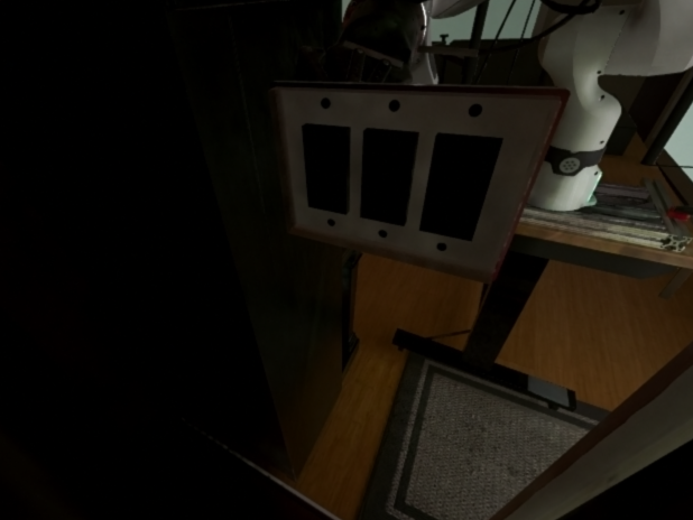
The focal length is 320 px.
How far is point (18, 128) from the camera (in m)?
0.543
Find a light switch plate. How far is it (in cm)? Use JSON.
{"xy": [453, 169], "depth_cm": 19.5}
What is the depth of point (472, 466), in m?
1.075
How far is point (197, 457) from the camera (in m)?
1.170
